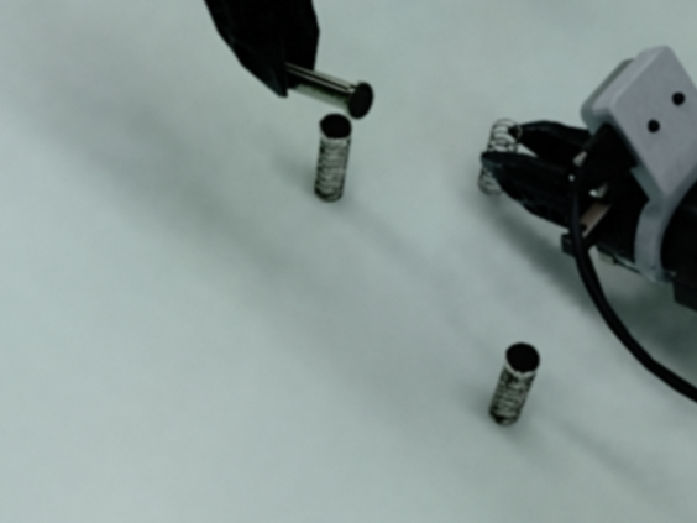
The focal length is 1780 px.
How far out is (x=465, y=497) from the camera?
850 millimetres

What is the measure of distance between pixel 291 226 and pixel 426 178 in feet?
0.257

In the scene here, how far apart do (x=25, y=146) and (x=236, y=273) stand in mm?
133

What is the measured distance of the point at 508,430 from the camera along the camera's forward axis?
869 mm

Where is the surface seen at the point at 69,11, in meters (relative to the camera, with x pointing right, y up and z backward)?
(-0.153, 0.137, -0.973)

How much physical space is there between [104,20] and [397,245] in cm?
20.8

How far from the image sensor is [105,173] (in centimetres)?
92.3

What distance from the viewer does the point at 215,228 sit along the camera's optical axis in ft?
2.993

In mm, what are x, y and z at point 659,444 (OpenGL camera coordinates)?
(152, -90, -872)

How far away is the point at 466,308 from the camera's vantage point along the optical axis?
901 mm

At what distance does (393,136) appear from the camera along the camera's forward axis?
0.949m

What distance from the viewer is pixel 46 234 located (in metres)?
0.903

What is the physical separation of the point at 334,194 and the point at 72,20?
0.587 ft

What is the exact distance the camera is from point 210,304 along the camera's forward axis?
2.921 feet

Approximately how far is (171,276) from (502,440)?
0.185 meters

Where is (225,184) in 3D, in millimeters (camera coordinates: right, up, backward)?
(-64, 40, -926)

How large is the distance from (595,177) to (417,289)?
0.148m

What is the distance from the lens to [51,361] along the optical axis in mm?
868
